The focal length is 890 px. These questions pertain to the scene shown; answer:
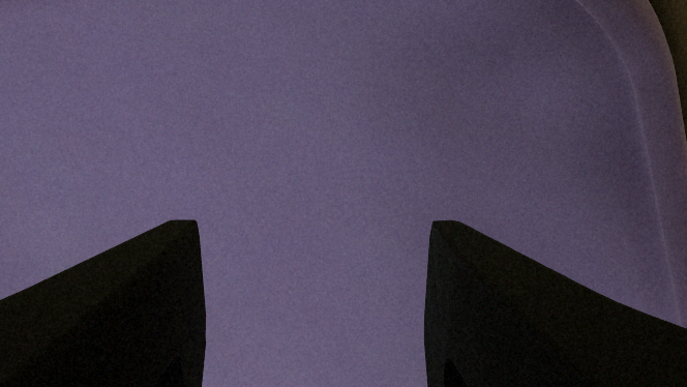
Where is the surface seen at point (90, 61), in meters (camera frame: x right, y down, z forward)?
(-0.043, -0.022, 0.151)

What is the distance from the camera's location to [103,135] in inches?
6.48

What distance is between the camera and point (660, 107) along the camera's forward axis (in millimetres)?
106

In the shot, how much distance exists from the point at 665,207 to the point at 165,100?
8.2 cm

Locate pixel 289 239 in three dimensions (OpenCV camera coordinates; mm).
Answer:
(-10, 9, 166)

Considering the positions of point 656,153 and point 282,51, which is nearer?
point 656,153

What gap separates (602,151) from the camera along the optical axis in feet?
0.406

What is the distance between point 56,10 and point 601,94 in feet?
0.286

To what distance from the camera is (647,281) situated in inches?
5.43

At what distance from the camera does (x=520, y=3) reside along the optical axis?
0.112m

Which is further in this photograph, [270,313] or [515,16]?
[270,313]

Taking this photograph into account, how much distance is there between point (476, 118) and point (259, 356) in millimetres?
96

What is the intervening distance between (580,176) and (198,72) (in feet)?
0.203

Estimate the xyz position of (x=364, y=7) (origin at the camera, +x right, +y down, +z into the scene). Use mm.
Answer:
(3, -25, 122)

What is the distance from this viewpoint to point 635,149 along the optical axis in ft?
0.391

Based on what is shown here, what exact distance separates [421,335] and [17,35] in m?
0.092

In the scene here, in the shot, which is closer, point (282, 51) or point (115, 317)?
point (115, 317)

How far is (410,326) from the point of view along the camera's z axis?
17.1cm

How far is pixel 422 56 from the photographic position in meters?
0.124

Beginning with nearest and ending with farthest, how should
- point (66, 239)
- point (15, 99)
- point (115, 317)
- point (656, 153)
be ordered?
point (115, 317) < point (656, 153) < point (15, 99) < point (66, 239)

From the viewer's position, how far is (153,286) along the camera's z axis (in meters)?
0.066

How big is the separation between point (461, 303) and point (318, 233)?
94 millimetres

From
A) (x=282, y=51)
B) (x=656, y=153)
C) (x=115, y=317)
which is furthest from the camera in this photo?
(x=282, y=51)
